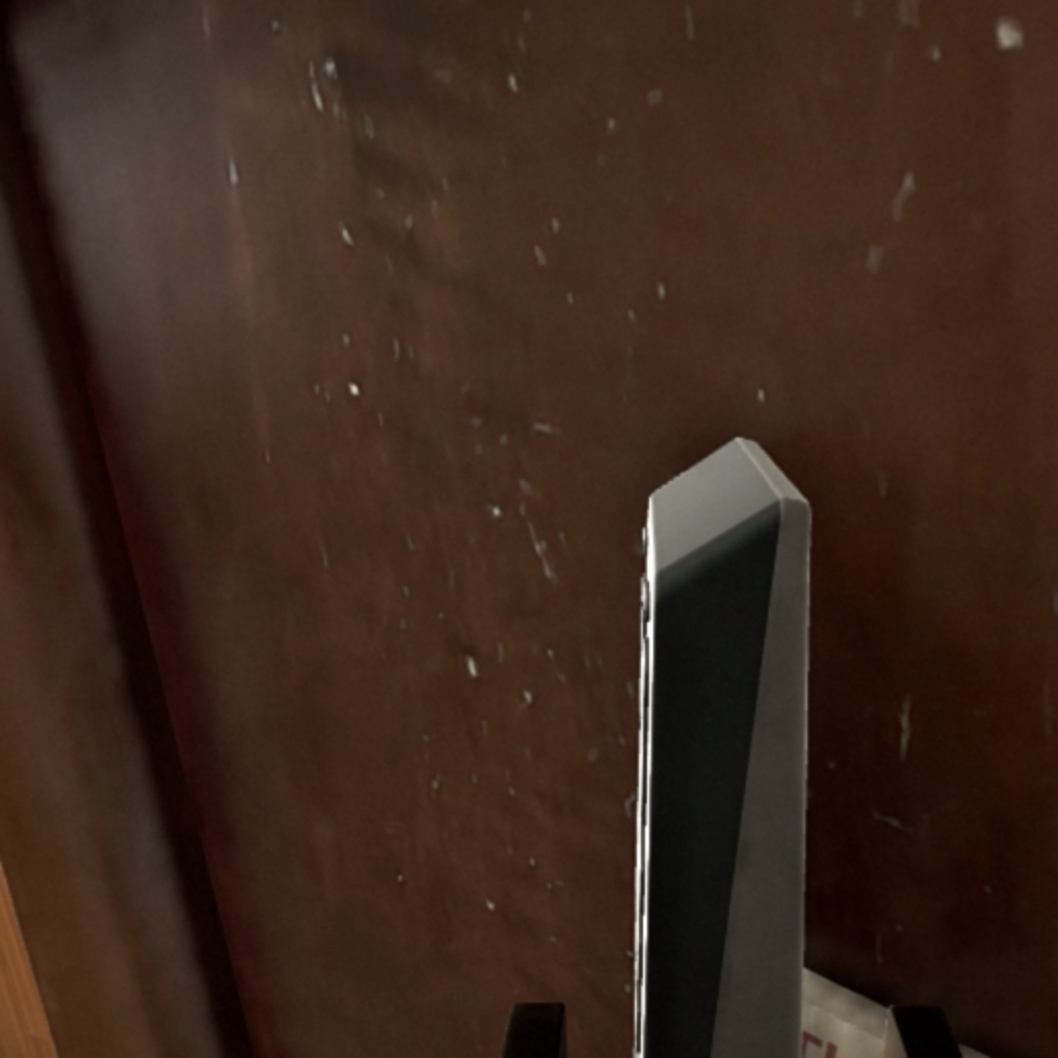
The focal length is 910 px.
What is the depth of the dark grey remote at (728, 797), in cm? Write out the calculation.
Physical span ≈ 1.8 cm
Edges: (639, 795), (804, 799)
Span in the image = sqrt((804 - 639)^2 + (799 - 795)^2) = 165 px
Depth = focal length * physical span / span in the image = 910 * 1.8 / 165 = 9.9 cm
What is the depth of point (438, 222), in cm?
14.8
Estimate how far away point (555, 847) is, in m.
0.17
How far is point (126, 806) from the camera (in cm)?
20.2
